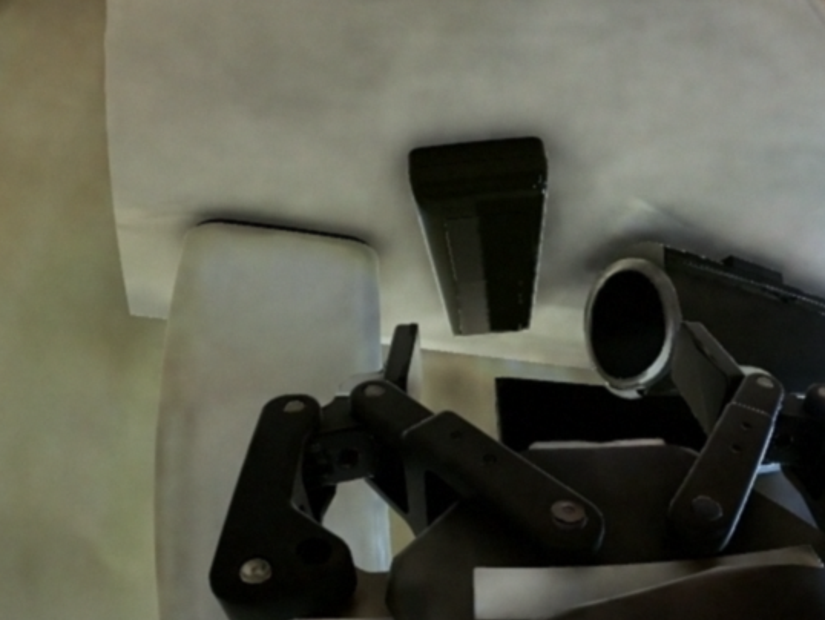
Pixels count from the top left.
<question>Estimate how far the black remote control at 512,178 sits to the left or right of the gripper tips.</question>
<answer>1 centimetre to the left.</answer>
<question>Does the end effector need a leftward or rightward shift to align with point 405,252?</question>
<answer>Left.</answer>
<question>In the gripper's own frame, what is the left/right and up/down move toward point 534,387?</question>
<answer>It's 3 centimetres to the right and 12 centimetres down.</answer>
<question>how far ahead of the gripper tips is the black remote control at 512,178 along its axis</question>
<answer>About 3 centimetres.</answer>
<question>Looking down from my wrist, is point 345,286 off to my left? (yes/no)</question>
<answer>Yes.</answer>
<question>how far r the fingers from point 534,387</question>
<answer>About 20 centimetres.</answer>
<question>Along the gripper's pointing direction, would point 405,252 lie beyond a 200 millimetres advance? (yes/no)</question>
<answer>No.</answer>
